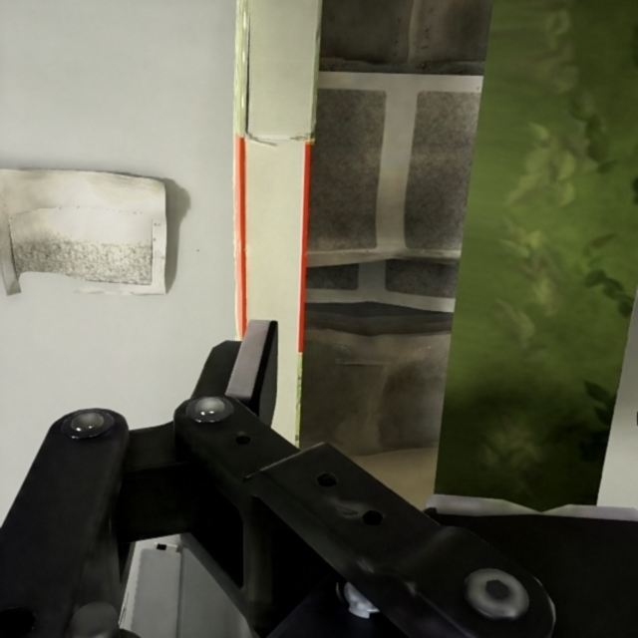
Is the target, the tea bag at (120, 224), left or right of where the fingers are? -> left
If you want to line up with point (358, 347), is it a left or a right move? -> left
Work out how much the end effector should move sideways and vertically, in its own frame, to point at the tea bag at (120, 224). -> 13.0 centimeters to the left, then 1.5 centimeters down
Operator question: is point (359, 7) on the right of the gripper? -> no
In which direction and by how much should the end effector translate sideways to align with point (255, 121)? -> 5.2 centimeters to the left
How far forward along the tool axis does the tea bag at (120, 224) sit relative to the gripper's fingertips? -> 15.6 centimeters
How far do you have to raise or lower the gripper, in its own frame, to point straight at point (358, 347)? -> 5.5 centimeters down
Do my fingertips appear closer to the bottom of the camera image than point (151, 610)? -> no
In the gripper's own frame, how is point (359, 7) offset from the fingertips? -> 2.0 centimeters to the left, then 7.8 centimeters up, then 12.2 centimeters forward
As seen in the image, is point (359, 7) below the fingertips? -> no
